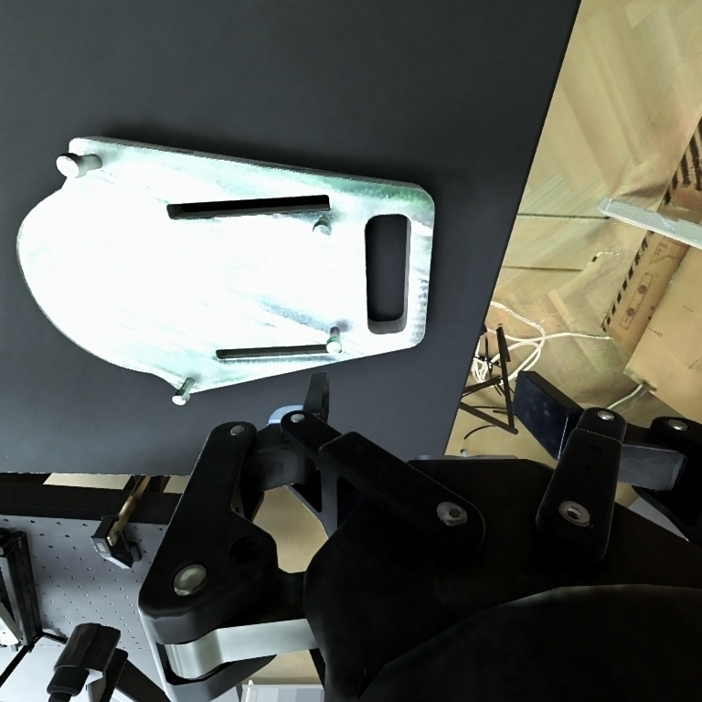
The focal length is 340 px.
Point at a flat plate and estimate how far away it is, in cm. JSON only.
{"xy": [252, 262], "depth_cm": 22.9}
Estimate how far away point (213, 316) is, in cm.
25.2
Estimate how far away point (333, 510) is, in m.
0.095
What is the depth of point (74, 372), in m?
0.307
